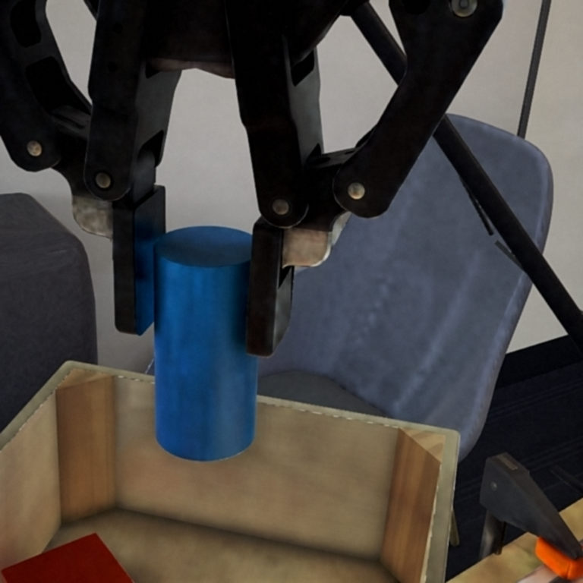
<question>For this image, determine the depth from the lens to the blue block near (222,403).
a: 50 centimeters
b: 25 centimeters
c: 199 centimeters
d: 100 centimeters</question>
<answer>b</answer>
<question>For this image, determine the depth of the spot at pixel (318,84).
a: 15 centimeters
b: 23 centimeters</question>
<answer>b</answer>
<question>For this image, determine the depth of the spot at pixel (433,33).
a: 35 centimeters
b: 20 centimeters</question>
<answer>b</answer>
